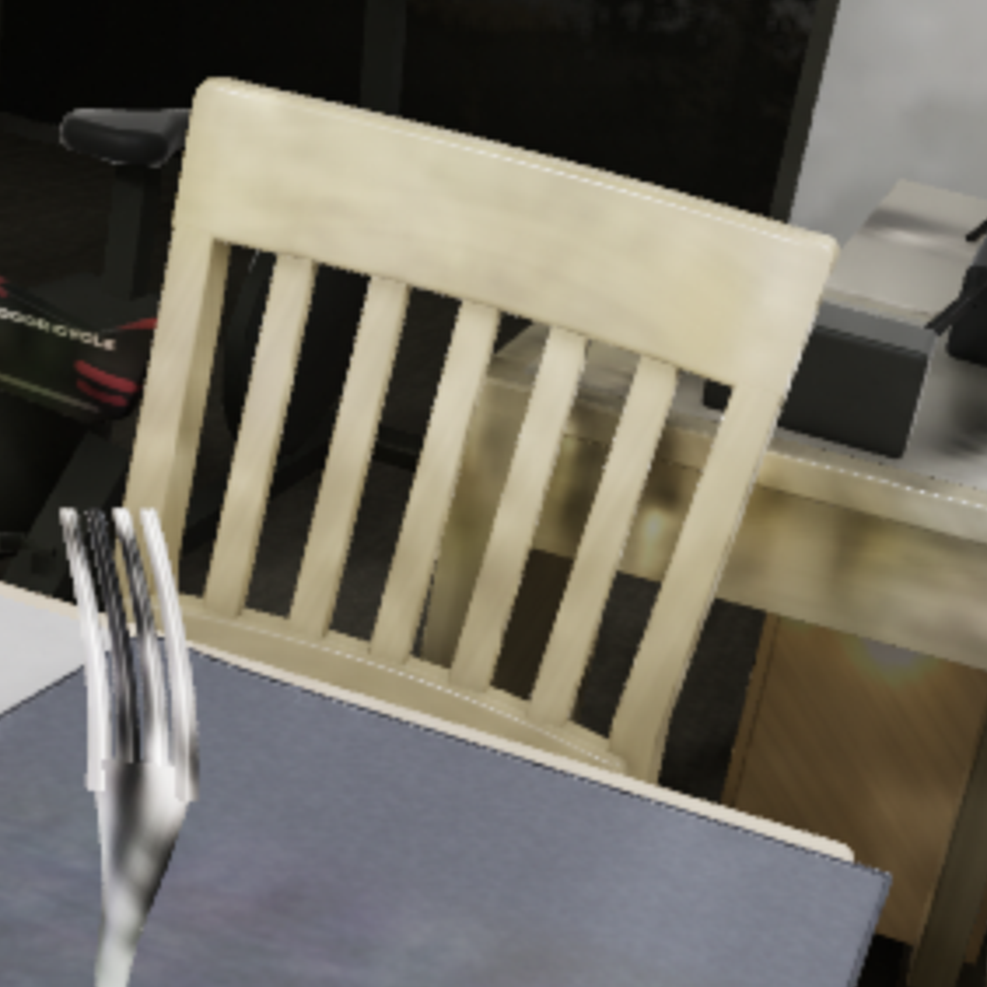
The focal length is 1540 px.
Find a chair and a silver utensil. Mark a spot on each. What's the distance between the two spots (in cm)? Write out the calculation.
Chair: pixel (477, 201), depth: about 98.2 cm
Silver utensil: pixel (152, 820), depth: about 23.6 cm
Gap across the image: about 19.2 cm
Depth gap = 98.2 - 23.6 = 74.6 cm
Straight-line distance = sqrt(gap across the image^2 + depth gap^2) = sqrt(19.2^2 + 74.6^2) = 77.0 cm
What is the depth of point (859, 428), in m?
1.082
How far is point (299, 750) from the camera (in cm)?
54.3
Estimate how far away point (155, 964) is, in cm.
43.1
